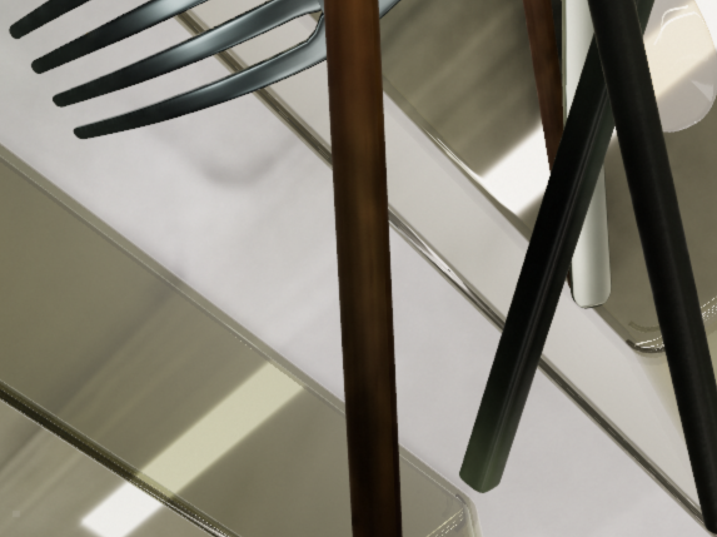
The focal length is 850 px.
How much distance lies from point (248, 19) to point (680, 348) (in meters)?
0.06

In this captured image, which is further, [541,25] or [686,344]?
[541,25]

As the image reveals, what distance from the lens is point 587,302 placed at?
20.8cm

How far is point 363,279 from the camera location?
8.7 centimetres

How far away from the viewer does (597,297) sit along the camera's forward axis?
8.19 inches

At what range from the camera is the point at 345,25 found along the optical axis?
0.295 feet

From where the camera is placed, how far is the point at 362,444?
85 millimetres

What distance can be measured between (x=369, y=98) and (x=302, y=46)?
23 millimetres

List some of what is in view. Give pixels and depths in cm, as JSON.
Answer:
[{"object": "brown wooden chopstick", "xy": [355, 75], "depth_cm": 8.9}, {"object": "fork", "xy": [195, 98], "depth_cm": 11.4}, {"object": "black chopstick", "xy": [620, 6], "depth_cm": 9.4}]

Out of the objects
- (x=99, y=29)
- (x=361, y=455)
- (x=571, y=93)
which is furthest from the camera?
(x=571, y=93)

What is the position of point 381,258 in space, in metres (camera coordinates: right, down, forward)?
(0.002, -0.001, 0.087)

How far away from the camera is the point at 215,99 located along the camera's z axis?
0.370 feet

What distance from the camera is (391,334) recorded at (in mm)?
87

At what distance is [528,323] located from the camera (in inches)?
5.32

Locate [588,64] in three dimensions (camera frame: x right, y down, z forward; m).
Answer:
(0.032, -0.029, 0.119)

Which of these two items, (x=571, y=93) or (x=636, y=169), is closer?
(x=636, y=169)

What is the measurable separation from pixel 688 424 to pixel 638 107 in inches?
1.39
